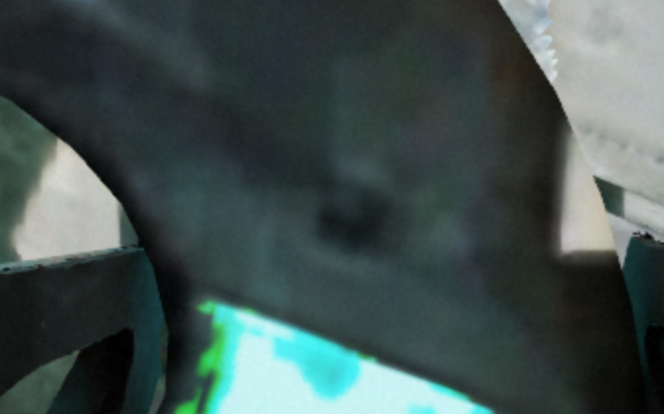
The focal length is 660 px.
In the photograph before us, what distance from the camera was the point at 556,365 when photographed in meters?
0.08

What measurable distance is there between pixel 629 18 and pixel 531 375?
136 mm

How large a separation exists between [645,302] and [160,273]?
0.200 ft

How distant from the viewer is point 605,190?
13.9 centimetres

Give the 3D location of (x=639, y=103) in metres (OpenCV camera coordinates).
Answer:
(0.087, -0.029, 0.180)

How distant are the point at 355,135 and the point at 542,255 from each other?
0.091ft

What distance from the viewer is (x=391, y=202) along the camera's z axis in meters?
0.08

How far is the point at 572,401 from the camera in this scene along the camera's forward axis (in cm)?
8.1

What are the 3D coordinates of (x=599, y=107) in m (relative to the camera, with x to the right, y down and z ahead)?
(0.076, -0.028, 0.181)

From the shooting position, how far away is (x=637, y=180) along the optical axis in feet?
0.59

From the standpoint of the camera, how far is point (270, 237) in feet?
0.27

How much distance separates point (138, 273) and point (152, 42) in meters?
0.03

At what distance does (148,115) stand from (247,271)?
2.3 centimetres

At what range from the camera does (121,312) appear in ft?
0.26

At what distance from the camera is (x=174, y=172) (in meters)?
0.08

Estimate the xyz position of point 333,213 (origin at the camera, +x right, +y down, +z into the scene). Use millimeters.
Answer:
(0, 1, 82)

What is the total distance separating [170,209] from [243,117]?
15 mm

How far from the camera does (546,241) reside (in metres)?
0.08
